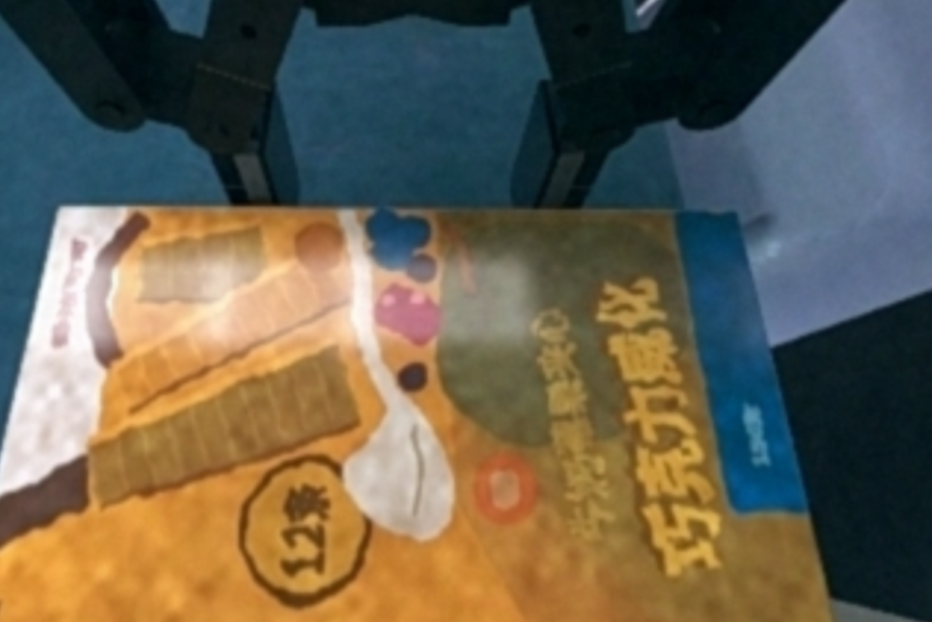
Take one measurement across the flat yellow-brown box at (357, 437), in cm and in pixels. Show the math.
Actual size ~ 15.1 cm
Edge pixels: (5, 435), (792, 440)
Size in the image = sqrt((792 - 5)**2 + (440 - 435)**2) = 787 px
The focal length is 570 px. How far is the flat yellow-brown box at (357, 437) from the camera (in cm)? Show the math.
Distance from the camera = focal length * actual size / size in the image = 570 * 15.1 / 787 = 10.9 cm
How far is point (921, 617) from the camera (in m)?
0.257
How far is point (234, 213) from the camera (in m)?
0.125
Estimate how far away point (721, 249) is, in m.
0.122
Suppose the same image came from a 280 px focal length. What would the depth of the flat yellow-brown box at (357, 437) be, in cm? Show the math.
Distance from the camera = focal length * actual size / size in the image = 280 * 15.1 / 787 = 5.4 cm
